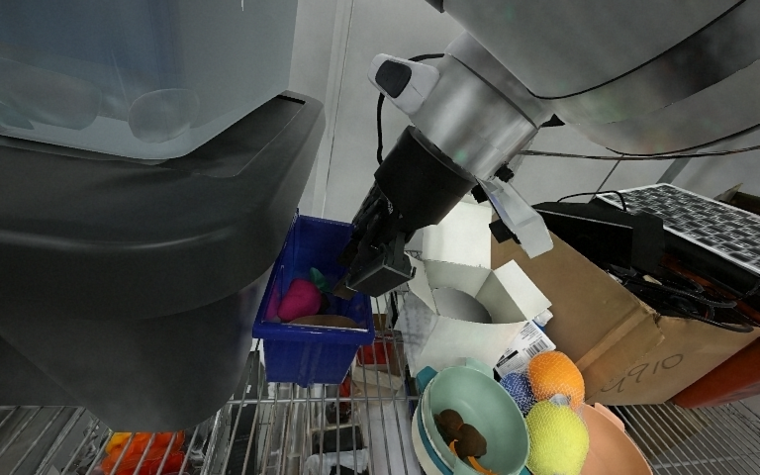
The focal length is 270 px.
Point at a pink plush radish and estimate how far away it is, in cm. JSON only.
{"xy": [302, 300], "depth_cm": 39.6}
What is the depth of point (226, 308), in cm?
22.3
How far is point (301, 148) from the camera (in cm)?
29.1
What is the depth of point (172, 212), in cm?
15.0
